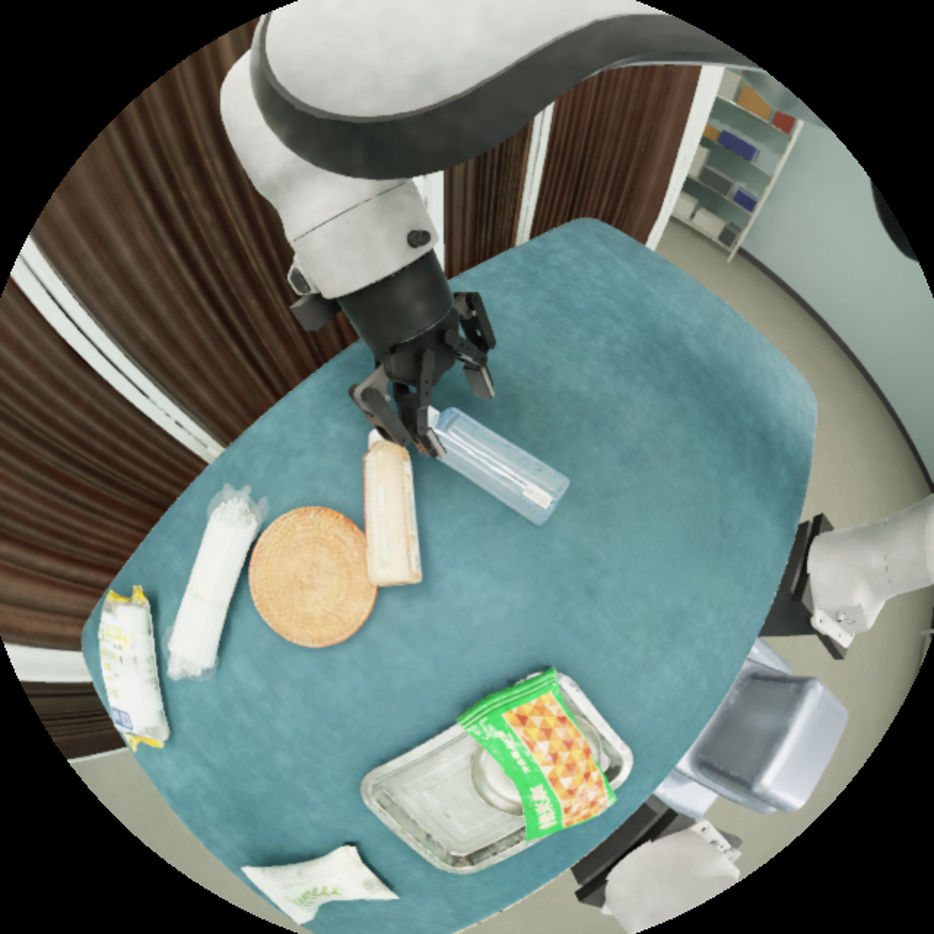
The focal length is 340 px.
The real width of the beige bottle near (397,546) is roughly 1.9 in.
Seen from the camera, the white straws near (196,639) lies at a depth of 9.9 in.
